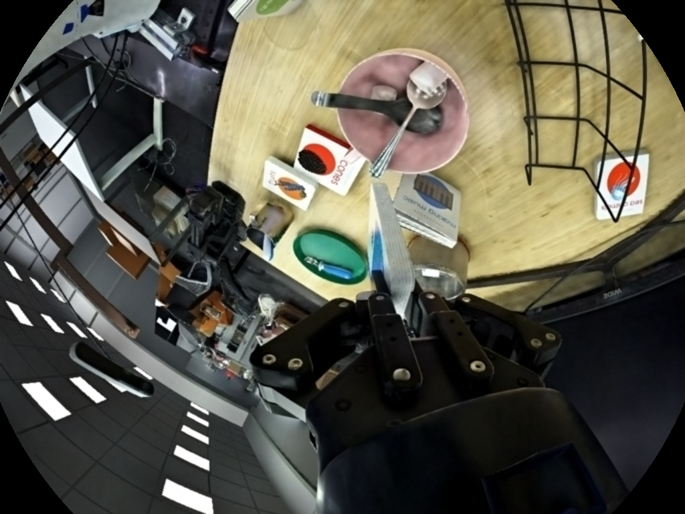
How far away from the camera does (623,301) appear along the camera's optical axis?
0.22 m

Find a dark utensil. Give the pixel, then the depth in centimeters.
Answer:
(389, 108), 24.9 centimeters

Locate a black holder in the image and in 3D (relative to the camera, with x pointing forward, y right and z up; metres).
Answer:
(519, 49), at (0.129, 0.151, 0.178)

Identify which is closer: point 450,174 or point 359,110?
point 359,110

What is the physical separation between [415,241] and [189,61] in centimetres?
54.0

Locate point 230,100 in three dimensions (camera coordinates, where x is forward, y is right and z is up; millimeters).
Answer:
(342, -186, 259)

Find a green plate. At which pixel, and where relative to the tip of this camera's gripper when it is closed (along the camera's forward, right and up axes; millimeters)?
(329, 245), offset (392, -61, 43)

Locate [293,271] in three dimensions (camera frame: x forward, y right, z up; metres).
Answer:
(0.748, -0.145, -0.043)

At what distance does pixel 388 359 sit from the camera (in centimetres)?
7.6

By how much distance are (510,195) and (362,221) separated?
0.26 meters

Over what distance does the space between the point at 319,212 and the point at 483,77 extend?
0.37m

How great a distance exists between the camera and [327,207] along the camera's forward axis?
18.65 inches

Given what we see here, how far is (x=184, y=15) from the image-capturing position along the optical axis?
231 millimetres

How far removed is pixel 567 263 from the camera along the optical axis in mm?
331

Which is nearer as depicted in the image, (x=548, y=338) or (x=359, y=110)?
(x=548, y=338)

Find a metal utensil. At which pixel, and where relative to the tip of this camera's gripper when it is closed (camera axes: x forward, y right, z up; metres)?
[414,98], offset (0.066, 0.046, 0.191)

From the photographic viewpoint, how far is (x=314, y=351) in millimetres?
106

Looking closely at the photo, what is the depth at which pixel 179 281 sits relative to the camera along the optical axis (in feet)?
5.20

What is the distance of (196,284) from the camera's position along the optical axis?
64.56 inches

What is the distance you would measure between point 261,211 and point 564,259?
1.920ft

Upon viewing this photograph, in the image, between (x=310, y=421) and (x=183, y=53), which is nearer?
(x=310, y=421)
